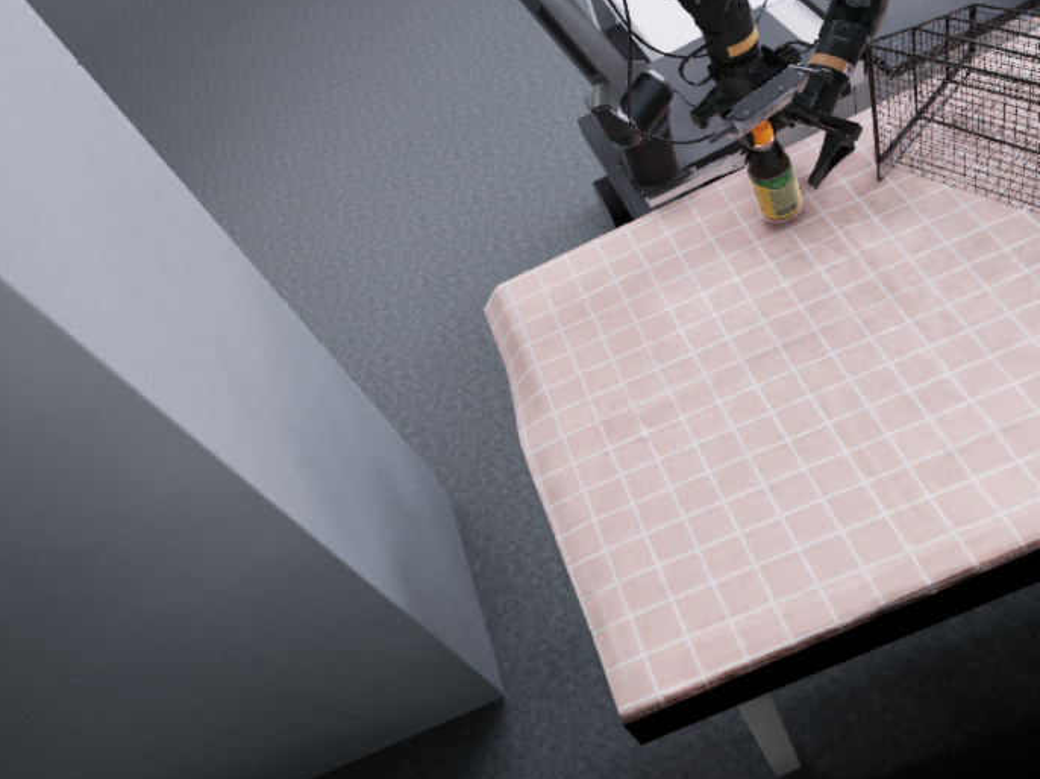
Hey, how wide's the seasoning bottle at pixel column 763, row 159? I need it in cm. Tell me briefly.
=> Approximately 5.3 cm.
